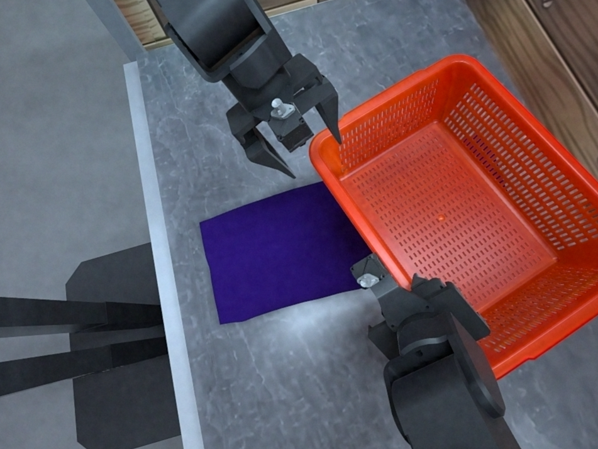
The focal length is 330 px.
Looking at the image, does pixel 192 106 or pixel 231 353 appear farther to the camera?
pixel 192 106

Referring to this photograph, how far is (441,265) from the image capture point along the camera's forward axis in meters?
0.50

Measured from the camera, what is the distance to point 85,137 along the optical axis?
5.095ft

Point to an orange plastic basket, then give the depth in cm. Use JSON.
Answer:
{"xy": [418, 186], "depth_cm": 53.3}

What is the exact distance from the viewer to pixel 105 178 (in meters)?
1.49

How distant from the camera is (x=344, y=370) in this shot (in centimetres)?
54.1

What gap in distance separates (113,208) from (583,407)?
1599 mm

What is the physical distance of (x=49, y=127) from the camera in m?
1.58

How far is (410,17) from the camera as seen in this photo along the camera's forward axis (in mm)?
718

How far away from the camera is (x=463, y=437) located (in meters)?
0.23

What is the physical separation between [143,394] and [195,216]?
72.2cm

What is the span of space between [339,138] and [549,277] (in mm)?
357

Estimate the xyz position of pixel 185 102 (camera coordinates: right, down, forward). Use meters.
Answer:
(-0.238, -0.256, 0.687)

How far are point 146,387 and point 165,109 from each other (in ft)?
2.75

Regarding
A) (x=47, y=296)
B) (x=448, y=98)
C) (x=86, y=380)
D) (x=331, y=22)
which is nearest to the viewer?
(x=448, y=98)

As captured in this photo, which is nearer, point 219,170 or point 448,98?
point 448,98

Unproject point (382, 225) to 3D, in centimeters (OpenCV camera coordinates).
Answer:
(12.9, 0.1, 52.0)

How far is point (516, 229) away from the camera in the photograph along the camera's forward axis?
1.668ft
